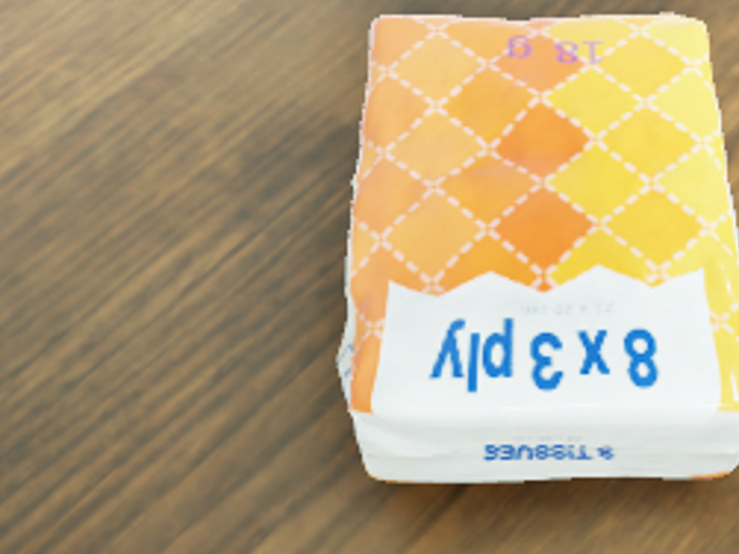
Checking: how far is pixel [39, 531] from the orange tissue pack seen at [484, 187]? Give it in meters.
Looks like 0.080 metres.

Is pixel [519, 411] more in the foreground than pixel [39, 531]? True or false?
true

Quick one: depth of the orange tissue pack seen at [484, 187]? Give it in meters.
Its depth is about 0.192 metres.

